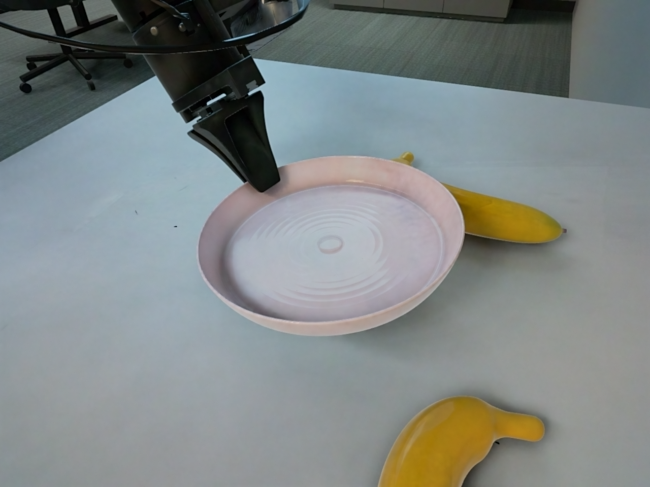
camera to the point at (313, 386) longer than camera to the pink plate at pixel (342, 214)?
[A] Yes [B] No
[B]
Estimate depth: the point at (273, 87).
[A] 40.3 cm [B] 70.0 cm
[B]
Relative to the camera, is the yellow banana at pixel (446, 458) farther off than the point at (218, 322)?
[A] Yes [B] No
[B]
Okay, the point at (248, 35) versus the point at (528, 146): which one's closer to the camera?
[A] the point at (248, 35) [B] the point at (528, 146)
[A]
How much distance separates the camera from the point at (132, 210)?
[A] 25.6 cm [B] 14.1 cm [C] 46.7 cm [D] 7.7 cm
[C]
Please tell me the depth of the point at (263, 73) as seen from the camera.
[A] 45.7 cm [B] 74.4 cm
[B]
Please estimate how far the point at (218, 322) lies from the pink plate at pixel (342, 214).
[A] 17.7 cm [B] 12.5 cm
[B]
